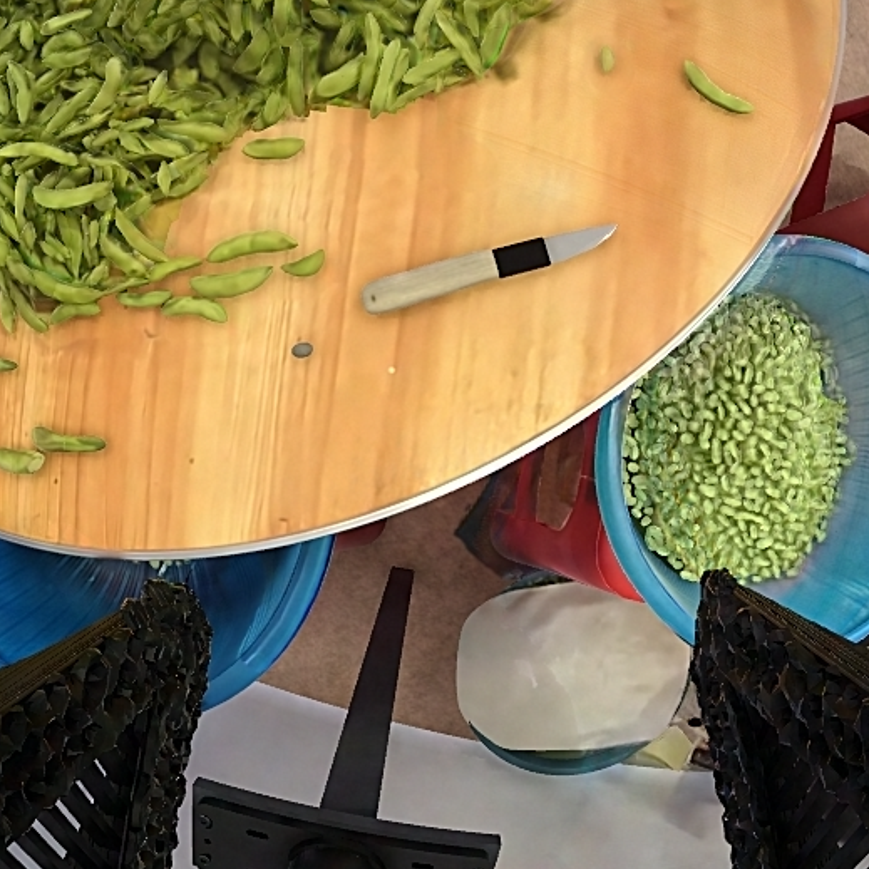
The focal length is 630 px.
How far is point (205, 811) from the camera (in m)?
0.323
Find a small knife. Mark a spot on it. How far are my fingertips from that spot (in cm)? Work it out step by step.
Where the fingertips would meet: at (444, 620), depth ≈ 9.4 cm
Small knife: at (483, 263), depth ≈ 35.6 cm
Forward = object depth - fingertip depth = 35.6 - 9.4 = 26.2 cm
Right of the fingertips ≈ 1.2 cm
Down from the fingertips ≈ -10.7 cm
Straight-line distance = sqrt(forward^2 + right^2 + down^2) = sqrt(26.2^2 + 1.2^2 + (-10.7)^2) = 28.3 cm
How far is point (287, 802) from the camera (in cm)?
34.5
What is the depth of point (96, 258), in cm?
34.0
